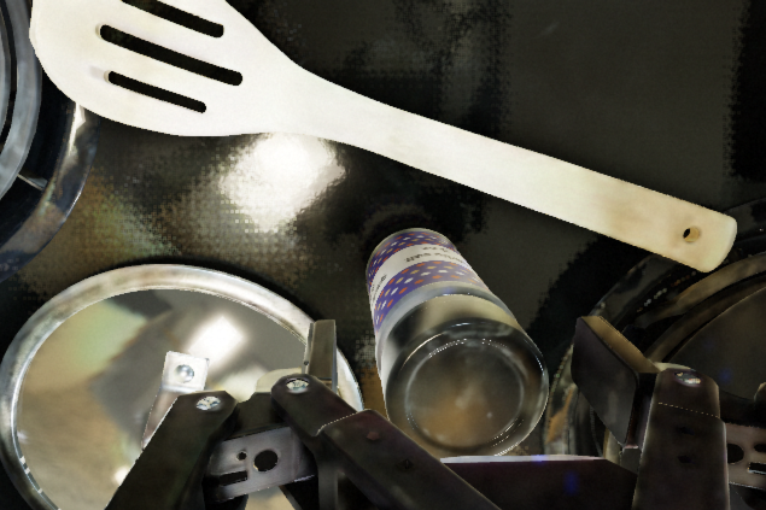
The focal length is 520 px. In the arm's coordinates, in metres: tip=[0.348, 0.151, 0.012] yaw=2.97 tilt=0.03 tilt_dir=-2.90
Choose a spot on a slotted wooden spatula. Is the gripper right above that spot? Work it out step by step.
Slotted wooden spatula: at (82, 68)
Spot straight below the gripper: (417, 269)
Gap right in the image ≈ -0.132 m
Gap up in the image ≈ 0.087 m
Image right, in the arm's axes = (cos(yaw), sin(yaw)) = (cos(2.97), sin(2.97)) = (-0.985, 0.171)
Image up, in the arm's axes = (-sin(yaw), cos(yaw)) = (-0.171, -0.985)
Move = gap right × image right + gap up × image up = -0.132 × (-0.985, 0.171) + 0.087 × (-0.171, -0.985) = (0.115, -0.108) m
Target = tip + move = (0.348, 0.151) + (0.115, -0.108) = (0.463, 0.043) m
Length of the move = √(0.115² + (-0.108)²) = 0.158 m
Lined up (within 0.02 m)? 0.158 ≥ 0.02, so no
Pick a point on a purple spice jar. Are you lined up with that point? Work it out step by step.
Purple spice jar: at (425, 271)
Spot straight below the gripper: (417, 269)
Gap right in the image ≈ -0.007 m
Gap up in the image ≈ 0.019 m
Image right, in the arm's axes = (cos(yaw), sin(yaw)) = (cos(2.97), sin(2.97)) = (-0.985, 0.171)
Image up, in the arm's axes = (-sin(yaw), cos(yaw)) = (-0.171, -0.985)
Move = gap right × image right + gap up × image up = -0.007 × (-0.985, 0.171) + 0.019 × (-0.171, -0.985) = (0.004, -0.020) m
Target = tip + move = (0.348, 0.151) + (0.004, -0.020) = (0.352, 0.131) m
Length of the move = √(0.004² + (-0.020)²) = 0.02040 m
Lined up (within 0.02 m)? 0.02040 ≥ 0.02, so no
